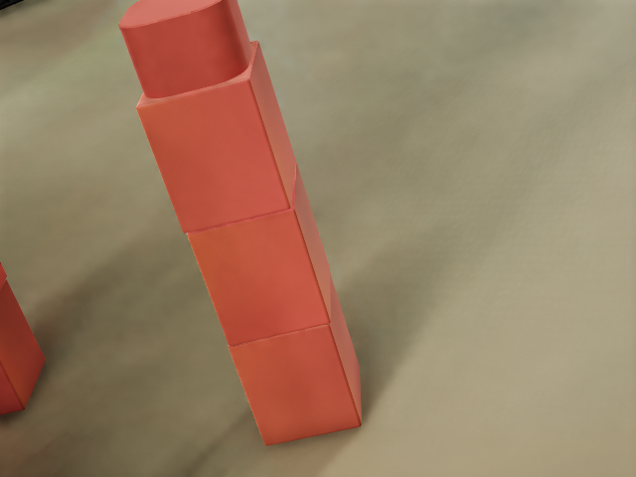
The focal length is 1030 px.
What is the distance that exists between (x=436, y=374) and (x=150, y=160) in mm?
277

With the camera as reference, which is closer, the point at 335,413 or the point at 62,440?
the point at 335,413

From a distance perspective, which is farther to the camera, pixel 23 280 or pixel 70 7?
pixel 70 7

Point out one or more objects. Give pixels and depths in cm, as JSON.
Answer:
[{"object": "red block", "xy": [292, 278], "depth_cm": 29.1}]

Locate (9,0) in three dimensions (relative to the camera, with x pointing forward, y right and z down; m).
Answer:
(1.032, -0.309, -0.238)

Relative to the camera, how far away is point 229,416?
13.35 inches

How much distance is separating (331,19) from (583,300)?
39.9cm

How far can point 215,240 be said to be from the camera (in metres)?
0.28

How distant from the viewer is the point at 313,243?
30.1 centimetres

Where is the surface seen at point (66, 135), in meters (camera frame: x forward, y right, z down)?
(0.634, -0.155, -0.063)

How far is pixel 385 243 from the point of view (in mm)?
411

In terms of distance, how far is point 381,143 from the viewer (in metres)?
0.50

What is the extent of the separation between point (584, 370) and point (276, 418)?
94 mm

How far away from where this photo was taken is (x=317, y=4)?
2.416ft

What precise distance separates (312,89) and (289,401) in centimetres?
30.6

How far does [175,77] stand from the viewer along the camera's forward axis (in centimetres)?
26.4

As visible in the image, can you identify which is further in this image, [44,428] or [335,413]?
[44,428]

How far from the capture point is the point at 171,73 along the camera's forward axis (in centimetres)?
26.3
